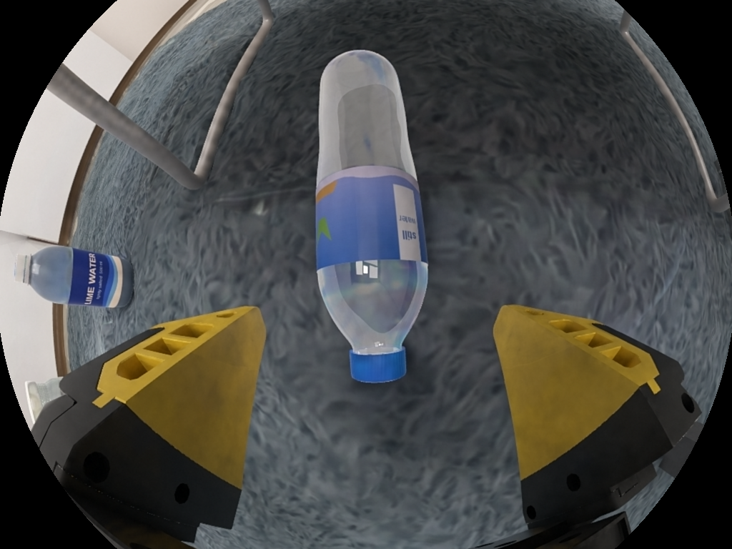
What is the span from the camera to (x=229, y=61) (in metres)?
0.232

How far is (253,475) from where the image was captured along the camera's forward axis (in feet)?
0.517

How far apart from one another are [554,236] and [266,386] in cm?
22.3

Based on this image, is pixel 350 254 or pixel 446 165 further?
pixel 446 165

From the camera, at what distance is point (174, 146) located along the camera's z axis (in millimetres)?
233

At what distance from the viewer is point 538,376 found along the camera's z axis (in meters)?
0.061

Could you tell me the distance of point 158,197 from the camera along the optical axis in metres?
0.223

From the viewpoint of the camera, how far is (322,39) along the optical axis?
0.197 metres

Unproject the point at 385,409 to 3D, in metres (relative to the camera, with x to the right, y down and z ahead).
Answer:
(0.012, 0.084, 0.143)

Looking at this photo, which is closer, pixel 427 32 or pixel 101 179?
pixel 427 32

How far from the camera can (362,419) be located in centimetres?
14.3

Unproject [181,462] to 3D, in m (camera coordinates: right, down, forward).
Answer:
(-0.041, 0.042, 0.035)

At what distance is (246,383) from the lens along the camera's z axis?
7.3 cm

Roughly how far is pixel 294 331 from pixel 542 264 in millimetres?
165

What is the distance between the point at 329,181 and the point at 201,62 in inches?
17.29

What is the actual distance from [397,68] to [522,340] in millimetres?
223

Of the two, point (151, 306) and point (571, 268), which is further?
point (151, 306)
